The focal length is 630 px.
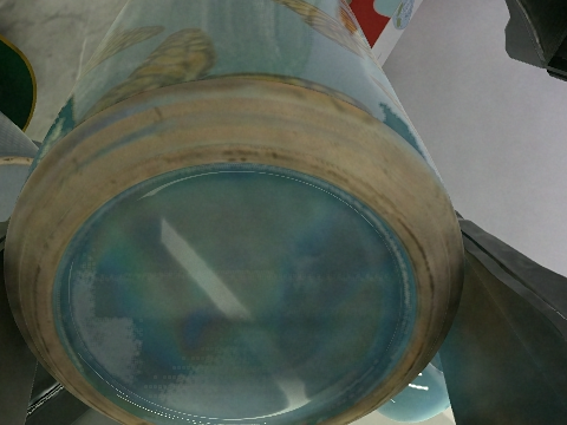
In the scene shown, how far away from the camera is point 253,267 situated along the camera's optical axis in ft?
0.365

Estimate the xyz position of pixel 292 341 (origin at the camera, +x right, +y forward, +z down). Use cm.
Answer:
(0.2, 12.1, 2.5)

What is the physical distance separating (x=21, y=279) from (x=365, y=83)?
70mm

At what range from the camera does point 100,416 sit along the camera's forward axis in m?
0.522

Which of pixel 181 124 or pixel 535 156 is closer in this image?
pixel 181 124

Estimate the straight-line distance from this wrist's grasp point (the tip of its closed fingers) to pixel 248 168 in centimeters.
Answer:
3.9

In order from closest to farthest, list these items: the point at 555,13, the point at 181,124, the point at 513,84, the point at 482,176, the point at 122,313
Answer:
the point at 181,124 → the point at 122,313 → the point at 555,13 → the point at 513,84 → the point at 482,176

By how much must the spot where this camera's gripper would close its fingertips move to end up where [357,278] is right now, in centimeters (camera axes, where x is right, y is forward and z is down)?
(2.4, -2.5, 1.6)

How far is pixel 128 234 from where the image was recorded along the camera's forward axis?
0.346 feet

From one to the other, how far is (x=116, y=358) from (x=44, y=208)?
0.036 metres

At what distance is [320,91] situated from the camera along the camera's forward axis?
0.327 ft

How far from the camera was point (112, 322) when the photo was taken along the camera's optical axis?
11.6cm

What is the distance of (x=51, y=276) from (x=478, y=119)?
69.5 cm

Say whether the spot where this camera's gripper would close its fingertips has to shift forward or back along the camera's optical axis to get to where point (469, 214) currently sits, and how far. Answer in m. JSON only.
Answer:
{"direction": "forward", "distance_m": 0.664}

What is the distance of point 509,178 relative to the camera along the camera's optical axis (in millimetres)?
752

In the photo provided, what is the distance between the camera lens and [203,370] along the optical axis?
0.124m

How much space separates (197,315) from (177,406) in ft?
0.083

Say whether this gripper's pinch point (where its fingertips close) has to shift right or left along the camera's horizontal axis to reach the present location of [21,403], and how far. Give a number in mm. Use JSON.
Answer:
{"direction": "left", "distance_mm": 41}

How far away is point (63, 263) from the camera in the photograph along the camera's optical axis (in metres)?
0.107

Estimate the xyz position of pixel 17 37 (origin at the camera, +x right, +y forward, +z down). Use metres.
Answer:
(-0.132, 0.308, -0.087)

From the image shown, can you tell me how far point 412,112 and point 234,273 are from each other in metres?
0.701

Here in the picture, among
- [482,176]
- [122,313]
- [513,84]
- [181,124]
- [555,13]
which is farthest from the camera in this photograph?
[482,176]

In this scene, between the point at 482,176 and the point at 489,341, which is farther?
the point at 482,176

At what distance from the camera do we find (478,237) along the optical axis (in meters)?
0.121

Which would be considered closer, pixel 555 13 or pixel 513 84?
pixel 555 13

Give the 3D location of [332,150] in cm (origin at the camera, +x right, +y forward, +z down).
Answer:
(0.7, 9.7, -0.9)
